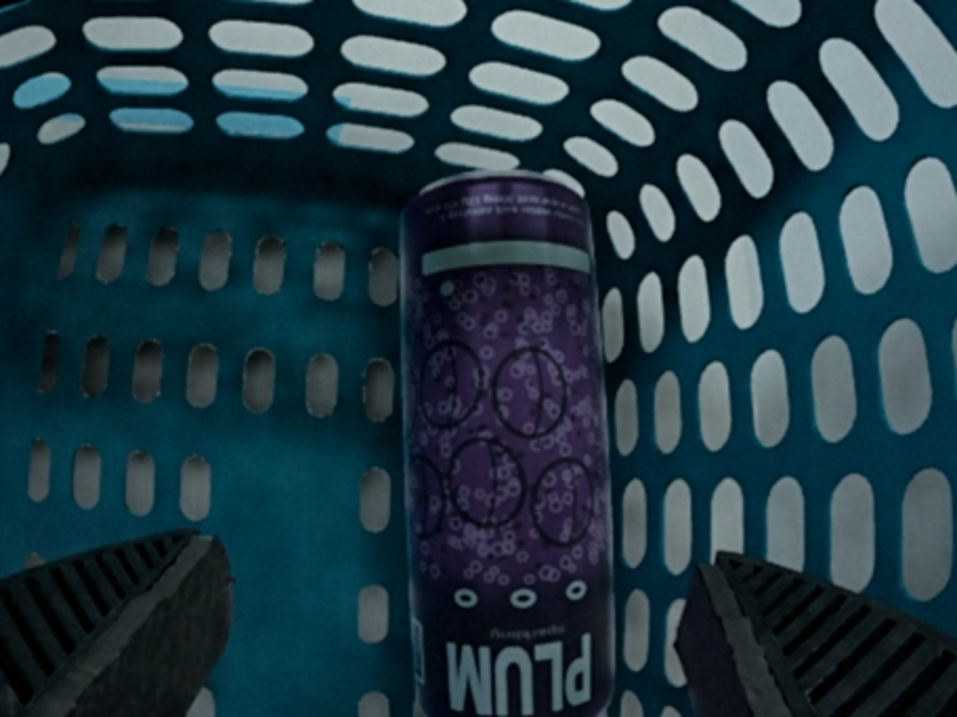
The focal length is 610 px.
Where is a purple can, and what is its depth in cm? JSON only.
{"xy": [487, 491], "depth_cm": 13.7}
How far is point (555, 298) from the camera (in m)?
0.151
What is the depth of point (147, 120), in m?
0.192
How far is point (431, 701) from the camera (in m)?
0.133
